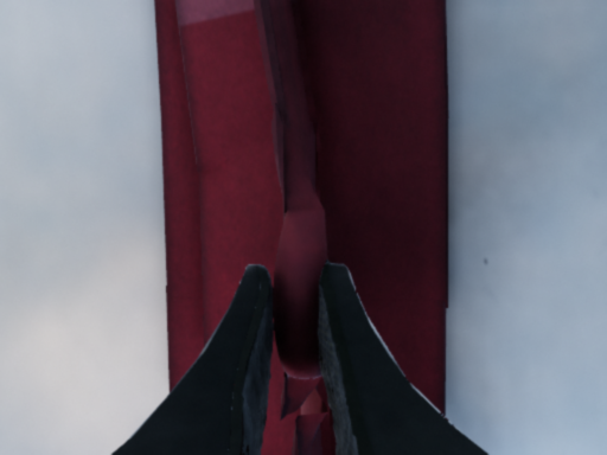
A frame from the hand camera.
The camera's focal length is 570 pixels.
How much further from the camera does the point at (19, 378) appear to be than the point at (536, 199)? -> That's about 2.6 inches.
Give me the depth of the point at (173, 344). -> It's about 10.6 inches away.
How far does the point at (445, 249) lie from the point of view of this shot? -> Approximately 9.3 inches.
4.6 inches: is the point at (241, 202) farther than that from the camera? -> Yep
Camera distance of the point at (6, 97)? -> The point at (6, 97) sits about 10.4 inches away.
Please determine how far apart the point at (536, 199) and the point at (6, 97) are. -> Around 9.4 inches.
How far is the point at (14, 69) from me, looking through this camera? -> Somewhere near 10.2 inches.
